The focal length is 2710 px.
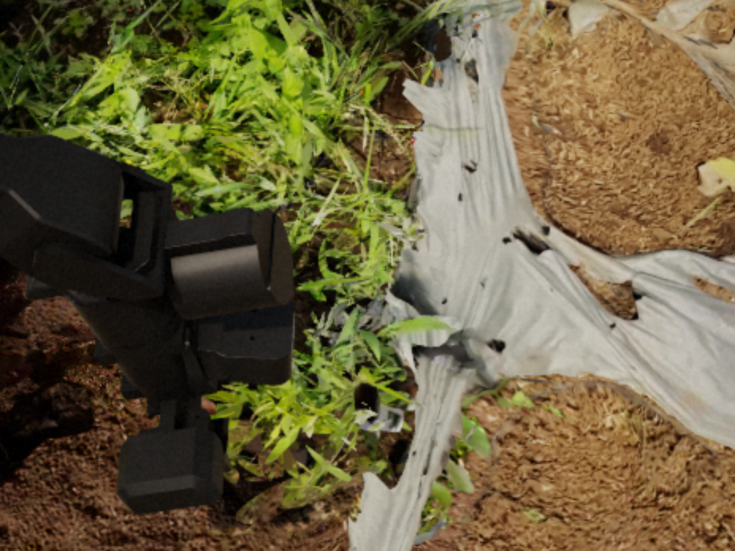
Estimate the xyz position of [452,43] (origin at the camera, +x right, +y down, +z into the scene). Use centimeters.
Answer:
(6.0, -16.5, 192.5)

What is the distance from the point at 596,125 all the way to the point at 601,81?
0.040 m

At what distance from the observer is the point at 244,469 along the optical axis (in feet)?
5.817

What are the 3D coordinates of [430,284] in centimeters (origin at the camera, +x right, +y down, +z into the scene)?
(4.2, 0.6, 180.7)

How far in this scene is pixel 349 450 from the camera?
1722 mm

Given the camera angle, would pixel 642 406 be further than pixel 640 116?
No

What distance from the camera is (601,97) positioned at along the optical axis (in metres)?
1.964

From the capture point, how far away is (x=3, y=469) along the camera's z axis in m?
1.770

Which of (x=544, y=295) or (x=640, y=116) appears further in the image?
(x=640, y=116)

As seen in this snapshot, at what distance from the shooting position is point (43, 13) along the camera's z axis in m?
2.009

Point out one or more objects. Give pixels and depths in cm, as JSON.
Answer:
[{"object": "broadleaf weed", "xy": [258, 509], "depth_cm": 174.7}, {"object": "green weed", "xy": [349, 353], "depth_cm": 177.8}]

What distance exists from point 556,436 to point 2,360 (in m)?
0.374

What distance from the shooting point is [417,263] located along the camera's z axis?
180.8 cm

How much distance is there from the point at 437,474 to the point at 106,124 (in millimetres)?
382

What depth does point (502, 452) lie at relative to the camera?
1791mm

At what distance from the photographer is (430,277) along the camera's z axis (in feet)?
5.928

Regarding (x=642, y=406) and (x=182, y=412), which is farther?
(x=642, y=406)

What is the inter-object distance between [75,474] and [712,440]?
0.416 m
